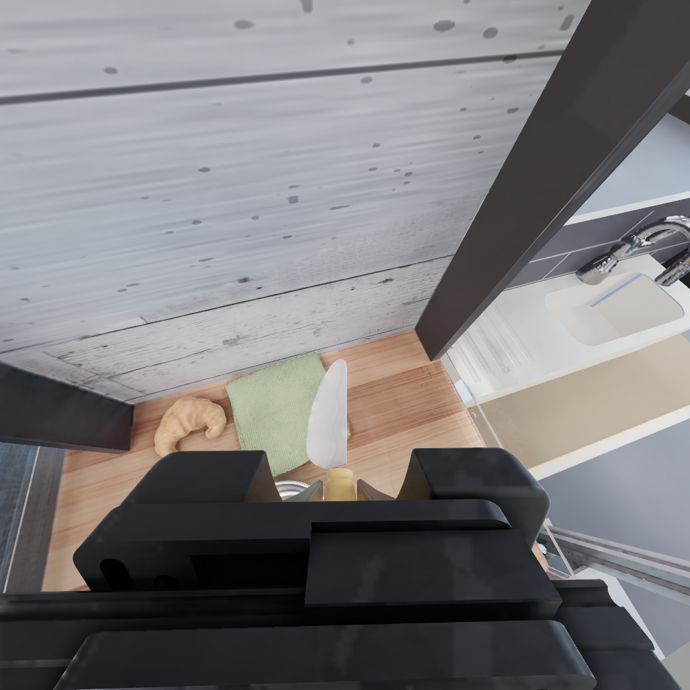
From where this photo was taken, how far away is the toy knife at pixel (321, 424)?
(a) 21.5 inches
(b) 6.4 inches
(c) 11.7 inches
b

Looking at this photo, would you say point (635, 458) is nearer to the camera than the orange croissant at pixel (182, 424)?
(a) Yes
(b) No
b

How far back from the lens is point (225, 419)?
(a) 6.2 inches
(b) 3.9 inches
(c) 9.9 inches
c

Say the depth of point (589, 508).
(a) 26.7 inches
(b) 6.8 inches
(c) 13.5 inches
a

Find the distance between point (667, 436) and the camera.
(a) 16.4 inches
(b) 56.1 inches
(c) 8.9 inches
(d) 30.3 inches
d

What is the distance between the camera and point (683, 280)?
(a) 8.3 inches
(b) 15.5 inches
b

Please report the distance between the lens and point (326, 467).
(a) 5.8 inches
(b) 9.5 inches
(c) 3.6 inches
a

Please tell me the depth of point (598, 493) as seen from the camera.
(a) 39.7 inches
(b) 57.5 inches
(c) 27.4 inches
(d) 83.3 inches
c

